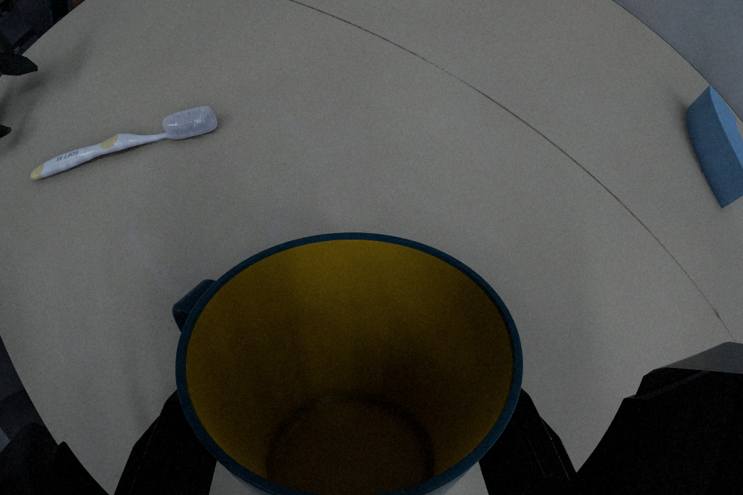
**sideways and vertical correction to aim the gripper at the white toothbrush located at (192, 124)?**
99 mm to the left, 65 mm up.

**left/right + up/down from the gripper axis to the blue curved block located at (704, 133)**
385 mm to the right, 103 mm up.

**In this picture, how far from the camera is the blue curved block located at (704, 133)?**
199 mm.

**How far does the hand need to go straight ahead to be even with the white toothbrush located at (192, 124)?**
147 mm.

